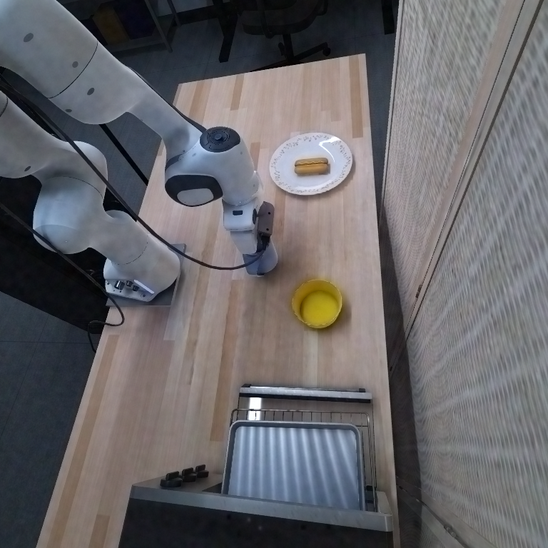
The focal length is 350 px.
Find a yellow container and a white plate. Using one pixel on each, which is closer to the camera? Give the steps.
Yellow container: pixel (321, 311), depth ~ 86.5 cm
White plate: pixel (326, 181), depth ~ 104.7 cm
Comparison: 86.5 < 104.7
Answer: yellow container
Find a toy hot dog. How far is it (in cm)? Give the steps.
Location: (322, 168)
Opposite edges: (294, 167), (327, 164)
Apparent size = sqrt((327 - 294)**2 + (167 - 164)**2) = 33 px
Actual size ~ 9.9 cm
Distance = focal length * actual size / apparent size = 350 * 9.9 / 33 = 105.0 cm
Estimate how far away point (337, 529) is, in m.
0.48
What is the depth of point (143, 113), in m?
0.64
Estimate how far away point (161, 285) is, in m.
0.95
